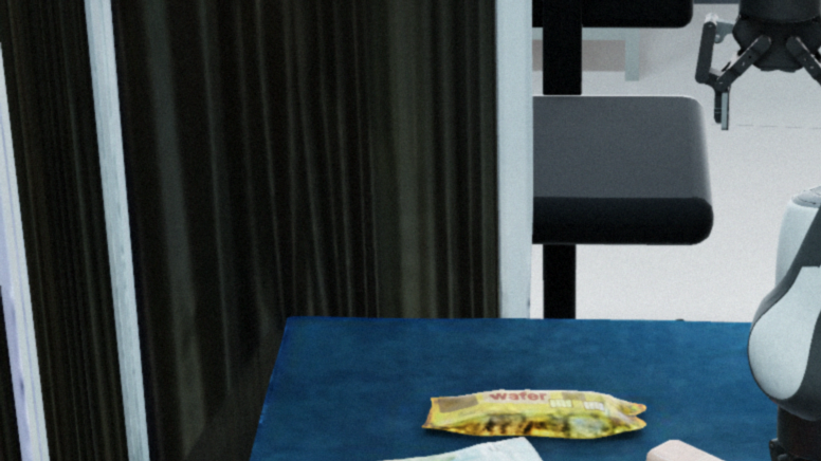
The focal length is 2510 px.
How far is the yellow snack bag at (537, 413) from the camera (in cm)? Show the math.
Actual span ≈ 20.0 cm
Opposite edges: (430, 410), (636, 416)
Span in pixels = √((636 - 430)² + (416 - 410)²) = 206 px
Depth = focal length × actual span / span in pixels = 2510 × 20.0 / 206 = 243.7 cm
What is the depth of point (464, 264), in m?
2.832
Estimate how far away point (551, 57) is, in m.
3.827
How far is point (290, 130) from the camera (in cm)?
259.2
